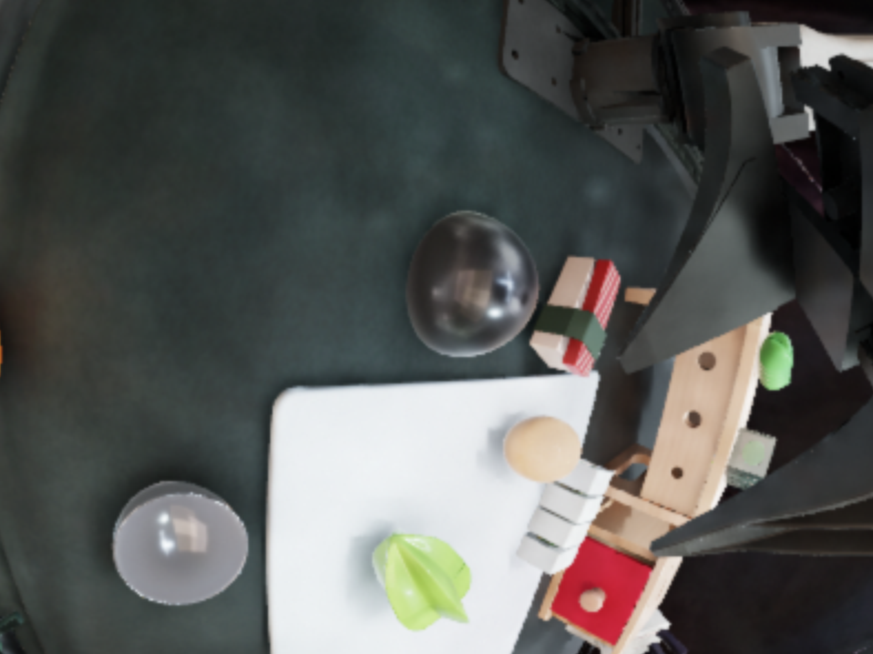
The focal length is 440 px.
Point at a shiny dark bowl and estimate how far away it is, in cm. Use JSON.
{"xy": [486, 302], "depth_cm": 18.7}
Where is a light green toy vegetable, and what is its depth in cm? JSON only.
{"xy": [426, 575], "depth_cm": 17.9}
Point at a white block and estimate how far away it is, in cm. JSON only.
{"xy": [572, 511], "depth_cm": 29.7}
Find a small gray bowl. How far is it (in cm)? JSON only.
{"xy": [178, 548], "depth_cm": 13.1}
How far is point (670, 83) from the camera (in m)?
0.220
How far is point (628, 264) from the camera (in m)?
0.370
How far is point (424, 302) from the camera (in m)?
0.192
